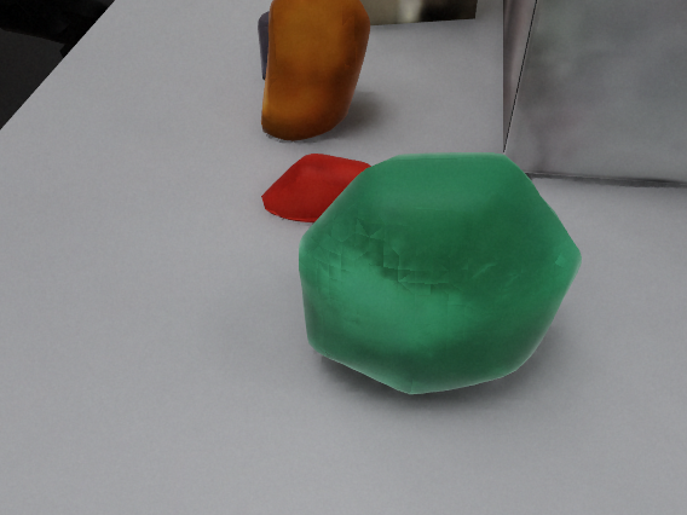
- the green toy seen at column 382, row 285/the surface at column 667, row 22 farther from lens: the surface at column 667, row 22
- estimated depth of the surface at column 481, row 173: 12 cm
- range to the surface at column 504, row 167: 13 cm
